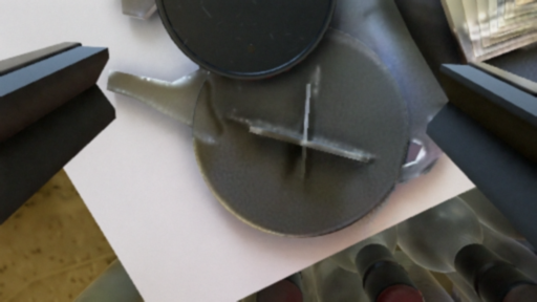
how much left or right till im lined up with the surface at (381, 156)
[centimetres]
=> 4.9 centimetres to the right.
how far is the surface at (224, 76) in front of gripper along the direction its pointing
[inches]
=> 1.5 inches.
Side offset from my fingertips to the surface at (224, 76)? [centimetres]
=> 2.0 centimetres to the left.
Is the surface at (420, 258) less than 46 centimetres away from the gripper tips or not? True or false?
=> True.
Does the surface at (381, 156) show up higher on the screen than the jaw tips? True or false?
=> False.
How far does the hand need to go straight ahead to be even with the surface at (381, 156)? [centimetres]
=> 4.0 centimetres.
